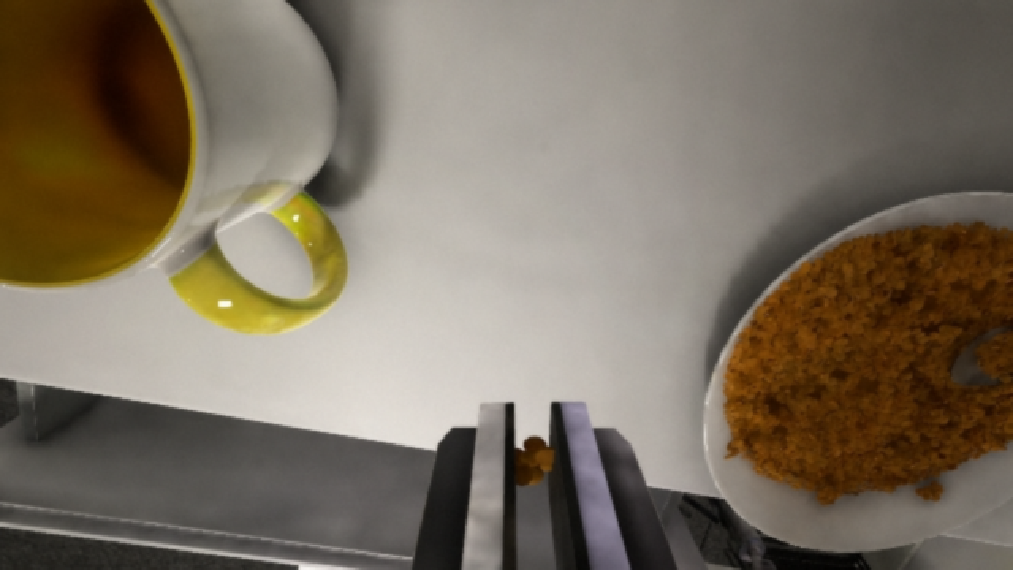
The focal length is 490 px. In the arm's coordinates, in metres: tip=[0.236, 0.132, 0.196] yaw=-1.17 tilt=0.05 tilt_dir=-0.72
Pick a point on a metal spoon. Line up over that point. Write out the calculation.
Metal spoon: pixel (969, 376)
Going straight down, the gripper lands at: (505, 255)
Gap right in the image ~ 0.214 m
Gap up in the image ~ -0.056 m
Image right, in the arm's axes = (cos(yaw), sin(yaw)) = (cos(-1.17), sin(-1.17)) = (0.390, -0.921)
Image up, in the arm's axes = (-sin(yaw), cos(yaw)) = (0.921, 0.390)
Move = gap right * image right + gap up * image up = 0.214 * (0.390, -0.921) + (-0.056) * (0.921, 0.390) = (0.032, -0.219) m
New position = tip + move = (0.236, 0.132) + (0.032, -0.219) = (0.268, -0.087) m
Length of the move = sqrt(0.032**2 + (-0.219)**2) = 0.221 m
Already lined up (within 0.02 m)? 0.221 >= 0.02, so no
